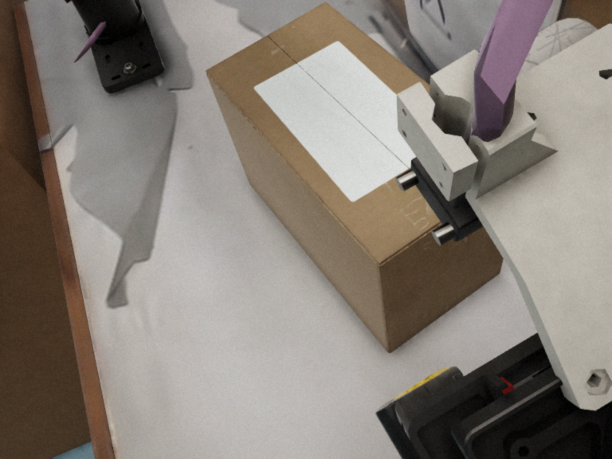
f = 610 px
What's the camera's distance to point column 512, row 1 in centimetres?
9.4 centimeters
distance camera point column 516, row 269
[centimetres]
12.5 centimeters
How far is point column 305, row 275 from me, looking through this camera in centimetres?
50.5 centimeters
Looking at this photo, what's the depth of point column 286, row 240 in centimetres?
52.7 centimeters
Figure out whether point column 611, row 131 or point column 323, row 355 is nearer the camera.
point column 611, row 131
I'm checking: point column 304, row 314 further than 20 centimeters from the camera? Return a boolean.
true
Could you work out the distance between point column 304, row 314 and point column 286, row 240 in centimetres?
7.3 centimeters
